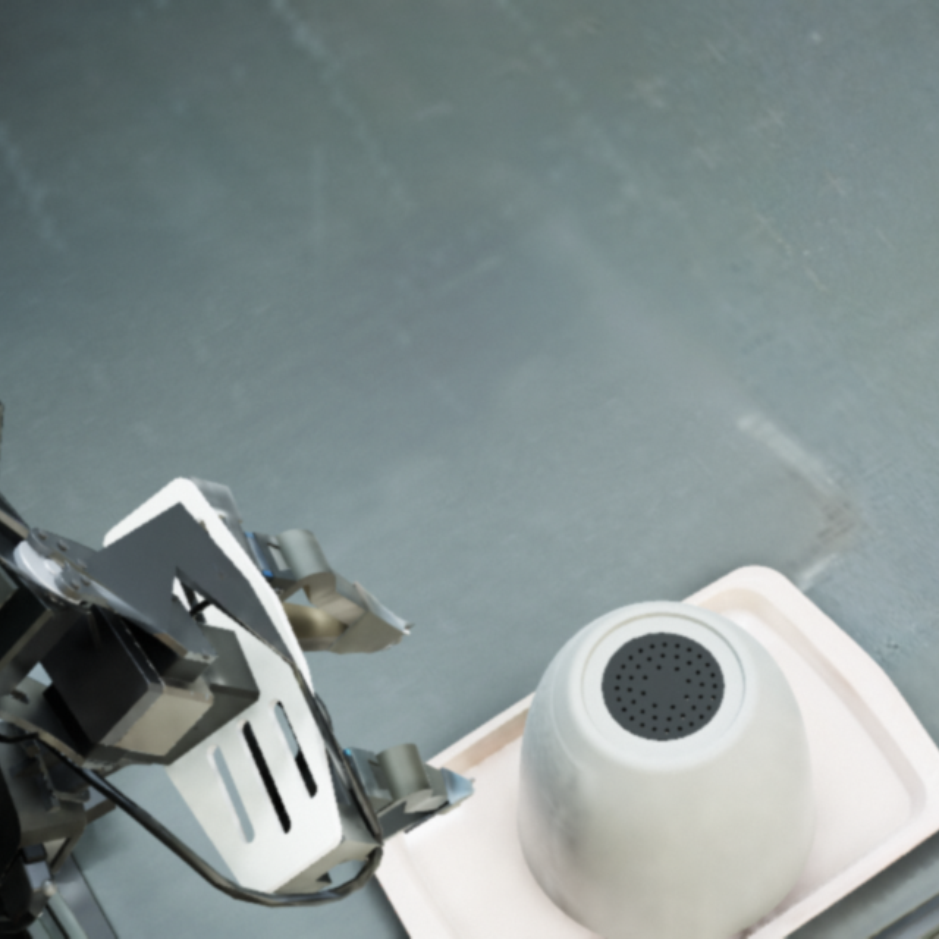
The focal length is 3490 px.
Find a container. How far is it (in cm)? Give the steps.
Location: (652, 816)
Opposite edges: (519, 770), (812, 770)
Size in the image = 812 - 519 = 293 px
True size ≈ 11.7 cm
Depth = focal length · true size / size in the image = 3490 · 11.7 / 293 = 139.4 cm
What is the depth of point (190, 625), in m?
1.132
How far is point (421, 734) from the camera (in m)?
1.484
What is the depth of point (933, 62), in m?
1.663
